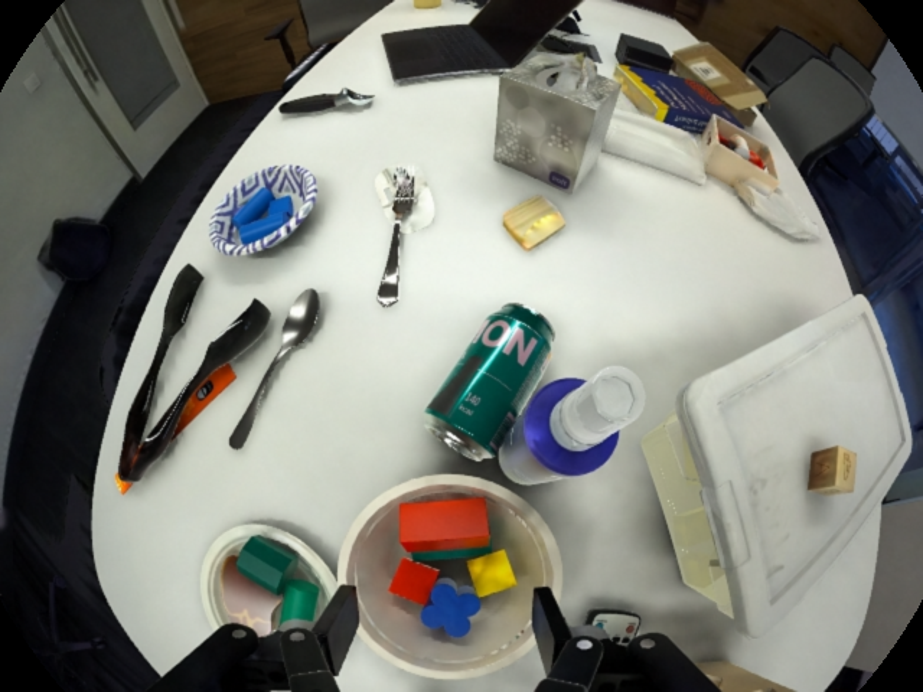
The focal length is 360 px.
Operator: Tell me whether the jaws would still fall short of the spray bottle located at x=538, y=447 once pushed 1.6 cm along their axis.
Robot: Yes.
Operator: Where does the gray tissue box located at x=547, y=139 sit laterally compared with the fingertips?
Robot: From here, 10.7 cm to the right.
Operator: Please give the horizontal and the vertical move that line up the jaws with the spray bottle located at x=538, y=447.
Robot: 4.3 cm to the right and 6.3 cm up to line up with the spray bottle located at x=538, y=447.
Operator: whats the distance to the red block located at x=417, y=535 from the gripper fingers
Robot: Around 9.3 cm to the red block located at x=417, y=535.
Operator: Give the lateral move that would center the gripper on the green soda can.
Robot: 2.5 cm to the right, roughly.
Operator: Tell me whether the spot at pixel x=842, y=353 is left or right of the end effector.
Robot: Right!
